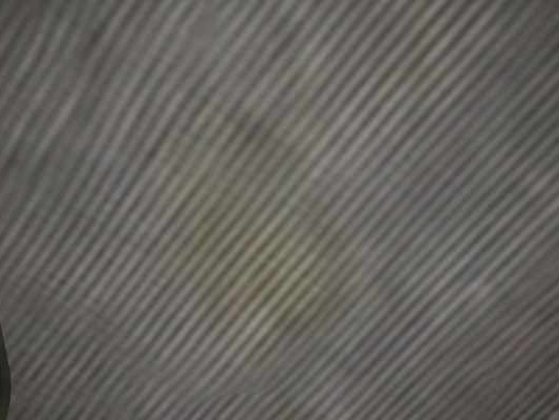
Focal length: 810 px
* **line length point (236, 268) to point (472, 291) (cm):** 5.6
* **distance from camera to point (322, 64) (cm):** 16.4
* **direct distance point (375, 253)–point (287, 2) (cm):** 6.1
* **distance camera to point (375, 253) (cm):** 18.6
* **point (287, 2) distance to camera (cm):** 15.8
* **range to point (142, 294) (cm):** 19.0
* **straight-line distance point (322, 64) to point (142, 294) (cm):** 6.9
